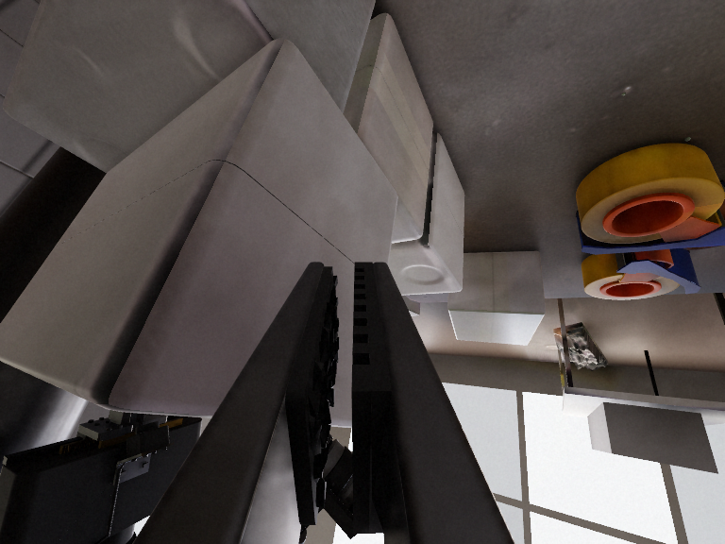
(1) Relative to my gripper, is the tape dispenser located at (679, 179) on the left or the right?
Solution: Right
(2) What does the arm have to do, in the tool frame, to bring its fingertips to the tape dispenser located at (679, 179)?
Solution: Right 312 mm, up 13 mm, forward 224 mm
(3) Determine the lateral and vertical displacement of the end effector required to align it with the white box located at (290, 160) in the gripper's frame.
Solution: Left 25 mm, up 33 mm
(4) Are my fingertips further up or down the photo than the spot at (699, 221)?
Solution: Down
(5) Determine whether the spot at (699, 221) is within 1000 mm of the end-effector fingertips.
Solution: Yes
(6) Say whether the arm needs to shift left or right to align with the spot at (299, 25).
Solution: Left
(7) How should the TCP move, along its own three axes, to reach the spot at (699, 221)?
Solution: Right 371 mm, down 31 mm, forward 242 mm
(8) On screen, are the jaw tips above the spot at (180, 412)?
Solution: Yes
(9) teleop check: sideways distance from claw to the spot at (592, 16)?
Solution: Right 184 mm
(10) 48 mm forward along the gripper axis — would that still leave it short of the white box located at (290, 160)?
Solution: Yes
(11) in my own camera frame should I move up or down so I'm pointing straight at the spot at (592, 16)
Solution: Up
